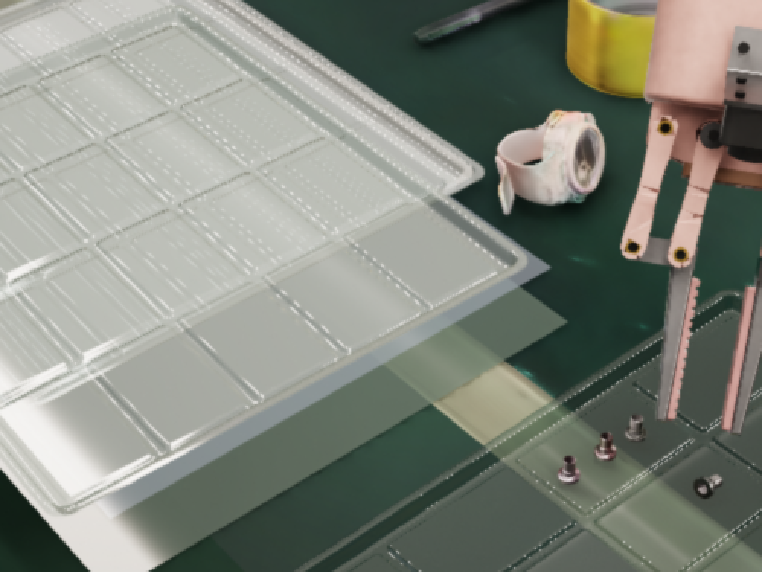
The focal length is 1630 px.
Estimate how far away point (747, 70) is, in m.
0.612
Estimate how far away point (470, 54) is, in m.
0.937
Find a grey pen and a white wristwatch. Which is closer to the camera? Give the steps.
Grey pen: at (499, 2), depth ≈ 96.2 cm
White wristwatch: at (581, 157), depth ≈ 81.4 cm
Compare the depths: 81.4 < 96.2
Closer to the camera: white wristwatch
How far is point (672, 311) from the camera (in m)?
0.635
